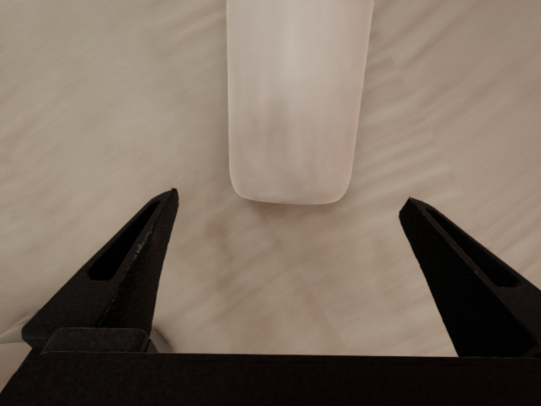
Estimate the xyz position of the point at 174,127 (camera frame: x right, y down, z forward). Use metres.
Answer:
(-0.067, -0.052, 0.185)

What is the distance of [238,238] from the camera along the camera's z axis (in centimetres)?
19.3

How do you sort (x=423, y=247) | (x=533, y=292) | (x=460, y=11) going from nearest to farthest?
1. (x=533, y=292)
2. (x=423, y=247)
3. (x=460, y=11)

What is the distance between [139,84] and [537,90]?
27.4cm

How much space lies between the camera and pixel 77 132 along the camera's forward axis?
0.184 m

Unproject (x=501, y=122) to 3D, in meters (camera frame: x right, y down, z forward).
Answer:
(0.162, -0.056, 0.187)

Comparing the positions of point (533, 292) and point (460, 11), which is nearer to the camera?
point (533, 292)

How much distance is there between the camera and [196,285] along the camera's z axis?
0.196 m

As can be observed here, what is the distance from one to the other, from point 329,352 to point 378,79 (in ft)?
0.660

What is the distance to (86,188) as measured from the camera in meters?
0.188

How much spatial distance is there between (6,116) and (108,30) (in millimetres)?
92

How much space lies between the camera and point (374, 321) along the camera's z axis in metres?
0.200

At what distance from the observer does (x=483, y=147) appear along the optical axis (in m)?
0.188

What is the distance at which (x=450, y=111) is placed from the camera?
0.609 feet

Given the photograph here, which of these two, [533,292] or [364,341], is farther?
[364,341]

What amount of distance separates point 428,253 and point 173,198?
0.106 m

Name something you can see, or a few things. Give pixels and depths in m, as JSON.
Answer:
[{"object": "cup", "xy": [274, 96], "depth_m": 0.116}]

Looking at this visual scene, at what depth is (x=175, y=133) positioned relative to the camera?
0.185m
